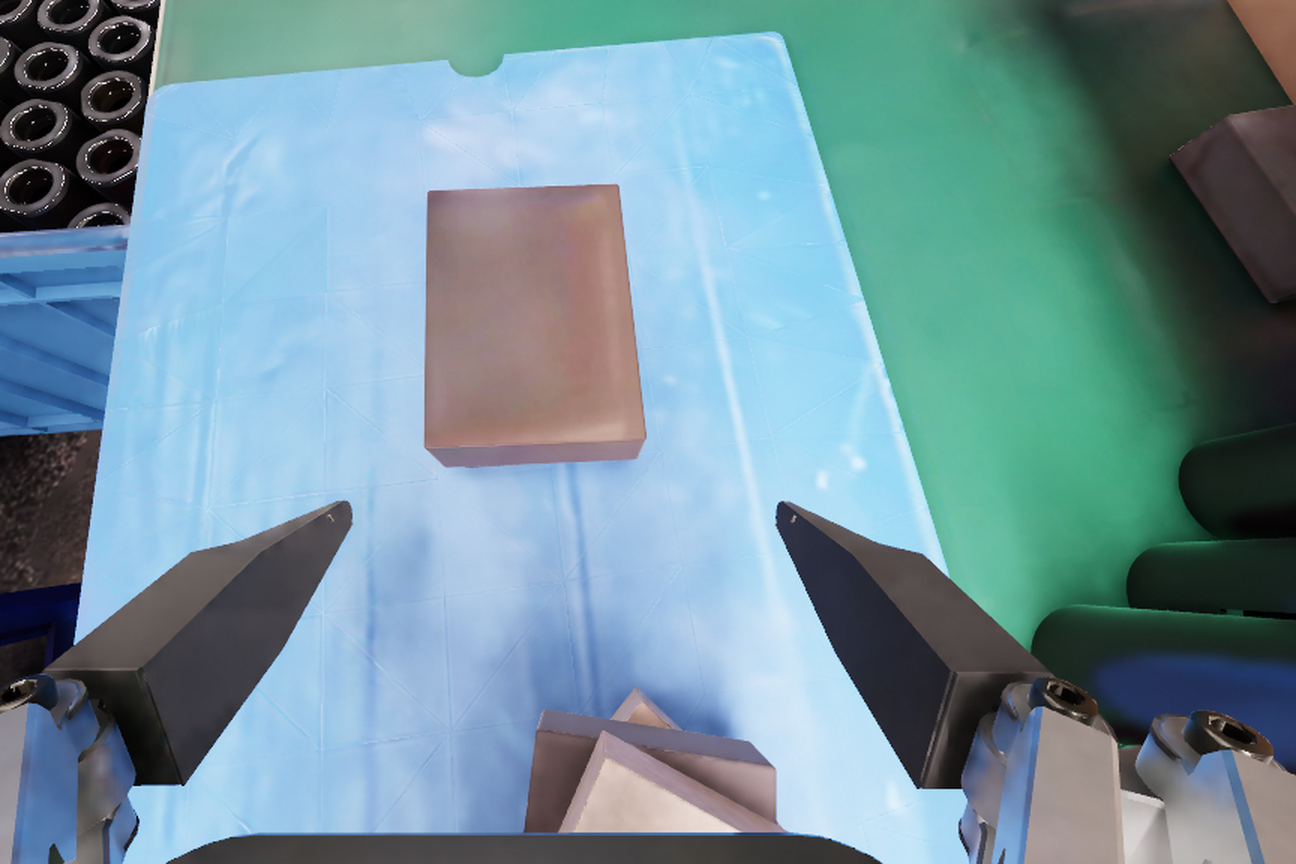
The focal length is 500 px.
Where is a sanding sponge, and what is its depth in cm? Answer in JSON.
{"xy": [495, 356], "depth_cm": 17.9}
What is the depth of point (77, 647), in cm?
6.6
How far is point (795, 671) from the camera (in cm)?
20.2
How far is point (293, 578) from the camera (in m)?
0.096
